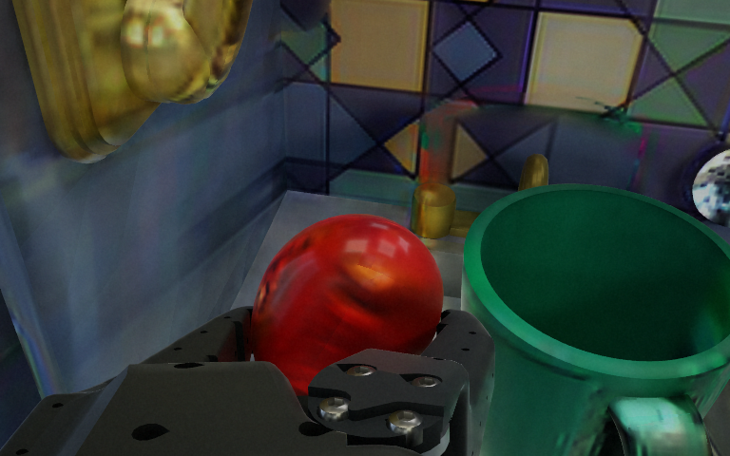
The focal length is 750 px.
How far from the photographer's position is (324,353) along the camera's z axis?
0.16 m

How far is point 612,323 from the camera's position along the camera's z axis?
323 millimetres

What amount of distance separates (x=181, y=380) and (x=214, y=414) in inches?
0.46

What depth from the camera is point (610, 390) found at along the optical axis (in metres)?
0.23

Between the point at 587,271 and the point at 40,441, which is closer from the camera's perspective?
the point at 40,441

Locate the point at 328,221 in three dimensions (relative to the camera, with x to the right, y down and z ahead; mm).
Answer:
(-8, -1, 167)

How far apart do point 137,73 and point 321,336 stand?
93 mm

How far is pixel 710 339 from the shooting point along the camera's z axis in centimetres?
27.3

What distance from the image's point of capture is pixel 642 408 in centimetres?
22.3

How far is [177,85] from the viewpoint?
203 mm

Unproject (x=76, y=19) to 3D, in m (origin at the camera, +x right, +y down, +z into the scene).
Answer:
(-0.069, -0.050, 0.178)

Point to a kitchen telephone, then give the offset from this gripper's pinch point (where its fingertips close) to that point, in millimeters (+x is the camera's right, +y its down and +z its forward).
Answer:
(58, 33), offset (-63, -69, -11)

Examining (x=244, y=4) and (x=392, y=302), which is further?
(x=244, y=4)

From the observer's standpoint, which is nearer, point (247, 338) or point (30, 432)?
point (30, 432)

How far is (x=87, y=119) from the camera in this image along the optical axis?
0.639 feet

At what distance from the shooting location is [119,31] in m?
0.20

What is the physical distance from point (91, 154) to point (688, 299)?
0.22 meters

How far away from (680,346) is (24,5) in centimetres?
25.6
